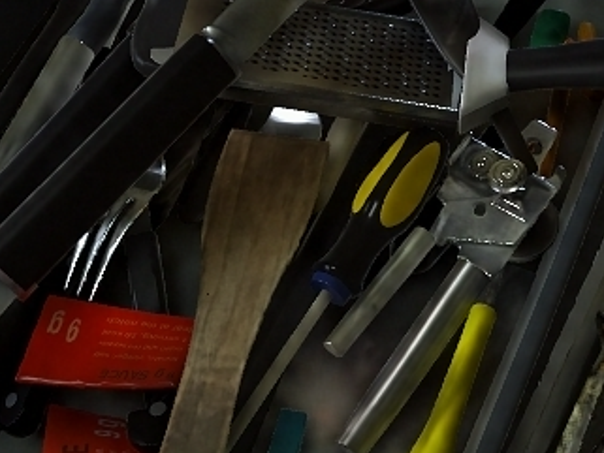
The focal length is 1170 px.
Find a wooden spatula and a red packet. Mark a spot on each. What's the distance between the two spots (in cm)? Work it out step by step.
Wooden spatula: at (251, 254), depth: about 51.9 cm
Red packet: at (89, 356), depth: about 50.0 cm
Gap in the image plane: about 7.9 cm
Depth gap = 51.9 - 50.0 = 1.9 cm
Distance = sqrt(gap in the image plane^2 + depth gap^2) = sqrt(7.9^2 + 1.9^2) = 8.1 cm
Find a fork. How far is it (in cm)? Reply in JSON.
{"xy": [142, 190], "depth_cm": 52.7}
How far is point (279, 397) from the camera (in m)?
0.513
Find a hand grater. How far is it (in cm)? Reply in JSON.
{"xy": [390, 55], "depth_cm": 57.1}
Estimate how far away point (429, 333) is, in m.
0.511
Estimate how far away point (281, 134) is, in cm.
58.2
